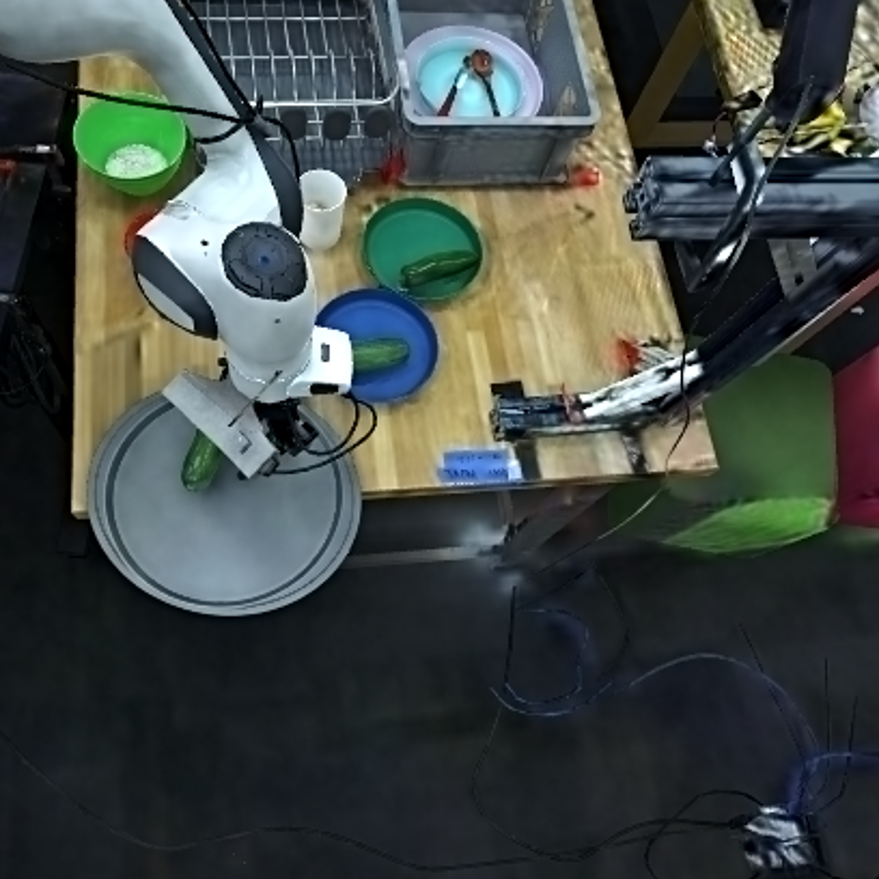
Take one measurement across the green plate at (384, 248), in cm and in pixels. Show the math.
Actual size ≈ 18.6 cm
Opposite edges: (366, 225), (478, 273)
Size in the image = √((478 - 366)² + (273 - 225)²) = 122 px
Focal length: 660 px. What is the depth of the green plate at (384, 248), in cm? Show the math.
Depth = focal length × actual size / size in the image = 660 × 18.6 / 122 = 100.6 cm
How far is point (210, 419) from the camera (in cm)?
68.8
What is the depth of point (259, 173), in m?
0.596
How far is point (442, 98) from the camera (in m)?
1.103
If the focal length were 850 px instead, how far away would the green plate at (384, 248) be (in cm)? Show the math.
Depth = focal length × actual size / size in the image = 850 × 18.6 / 122 = 129.6 cm
